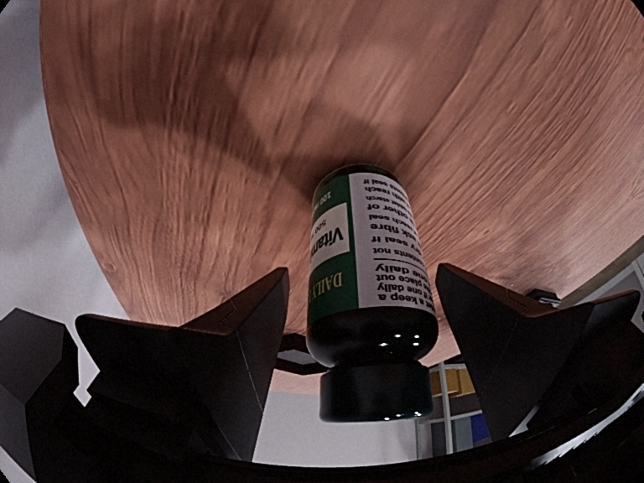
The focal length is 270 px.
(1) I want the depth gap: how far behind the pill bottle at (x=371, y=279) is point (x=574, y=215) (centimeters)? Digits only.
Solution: 6.0
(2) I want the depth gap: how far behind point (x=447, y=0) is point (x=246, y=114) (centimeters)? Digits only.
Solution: 4.2
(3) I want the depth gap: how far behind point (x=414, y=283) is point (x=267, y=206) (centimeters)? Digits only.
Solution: 6.4
